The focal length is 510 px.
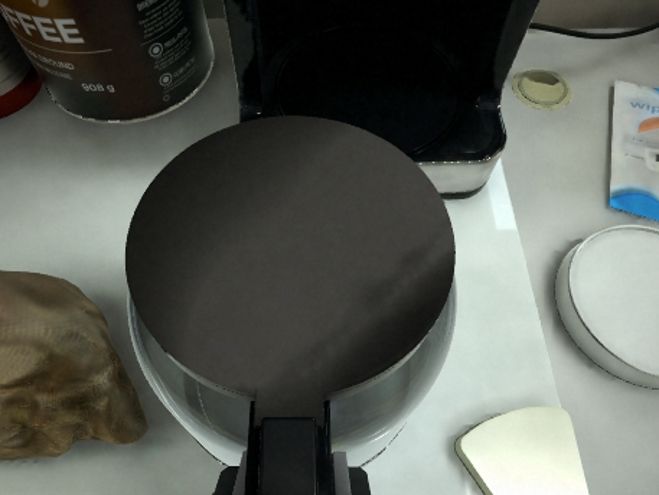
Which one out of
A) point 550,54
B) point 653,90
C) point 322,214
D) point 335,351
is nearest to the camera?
point 335,351

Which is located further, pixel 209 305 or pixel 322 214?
pixel 322 214

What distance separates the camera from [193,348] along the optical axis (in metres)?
0.163

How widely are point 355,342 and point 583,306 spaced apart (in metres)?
0.400

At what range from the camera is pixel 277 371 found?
0.160 meters

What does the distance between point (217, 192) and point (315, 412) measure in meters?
0.090

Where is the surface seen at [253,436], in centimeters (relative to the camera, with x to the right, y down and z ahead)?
(-2.4, 5.8, 15.7)

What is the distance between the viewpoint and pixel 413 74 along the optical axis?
41.7 centimetres

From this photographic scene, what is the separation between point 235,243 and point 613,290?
17.45 inches

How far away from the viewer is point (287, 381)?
0.521ft

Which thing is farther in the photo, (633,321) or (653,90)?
(653,90)

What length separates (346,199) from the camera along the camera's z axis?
0.195 metres

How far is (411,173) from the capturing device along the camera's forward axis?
20.4 cm

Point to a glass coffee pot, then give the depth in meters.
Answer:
(292, 345), 0.165 meters

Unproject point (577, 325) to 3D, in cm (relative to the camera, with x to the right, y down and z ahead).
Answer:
(23.2, 7.3, 48.6)

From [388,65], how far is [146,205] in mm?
290

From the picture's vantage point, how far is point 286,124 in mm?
215

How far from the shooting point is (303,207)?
0.630ft
